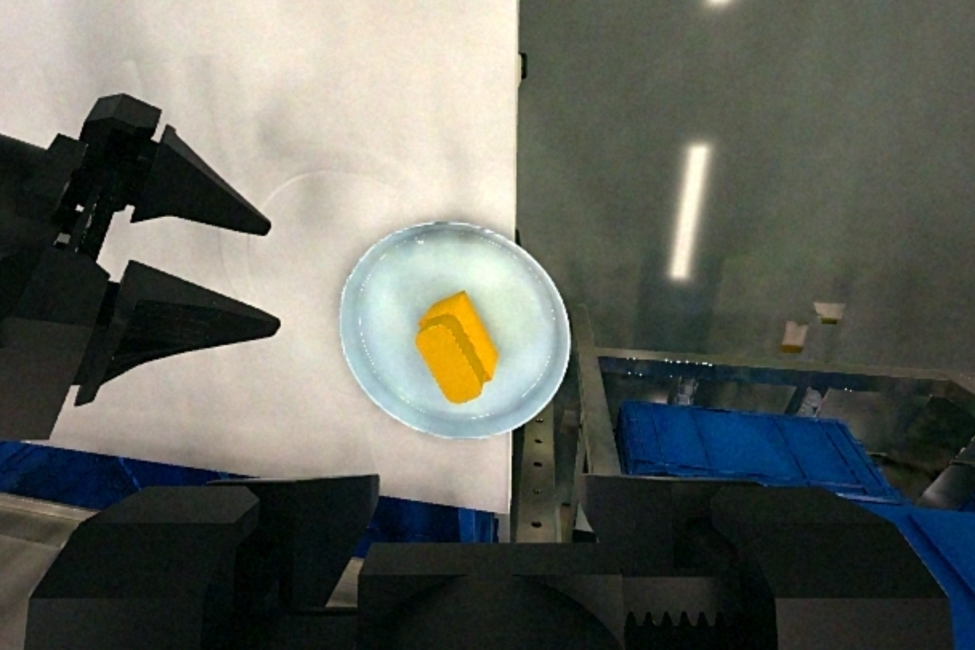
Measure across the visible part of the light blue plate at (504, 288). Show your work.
Physical size ≈ 18.6 cm
Edges: (371, 247), (537, 413)
Size in pixels = √((537 − 371)² + (413 − 247)²) = 235 px
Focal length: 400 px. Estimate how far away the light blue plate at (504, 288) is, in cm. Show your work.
Depth = focal length × physical size / size in pixels = 400 × 18.6 / 235 = 31.7 cm
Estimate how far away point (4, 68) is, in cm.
33.9
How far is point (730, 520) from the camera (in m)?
0.089
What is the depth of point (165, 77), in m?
0.314
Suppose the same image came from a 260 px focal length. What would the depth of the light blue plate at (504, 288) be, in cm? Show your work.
Depth = focal length × physical size / size in pixels = 260 × 18.6 / 235 = 20.6 cm
